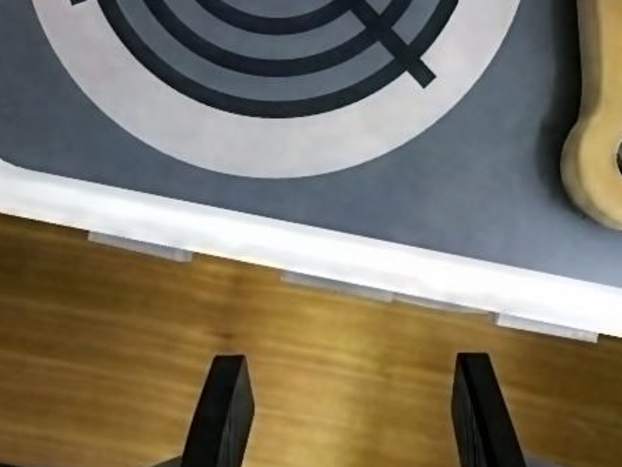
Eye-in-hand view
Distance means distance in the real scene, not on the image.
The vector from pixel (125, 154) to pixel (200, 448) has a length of 7 cm.
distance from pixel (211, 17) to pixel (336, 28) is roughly 3 cm
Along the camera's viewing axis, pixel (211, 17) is 12 cm out.
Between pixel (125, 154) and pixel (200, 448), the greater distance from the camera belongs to pixel (125, 154).
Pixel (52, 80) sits 12 cm from the camera.
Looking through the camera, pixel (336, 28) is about 12 cm away.
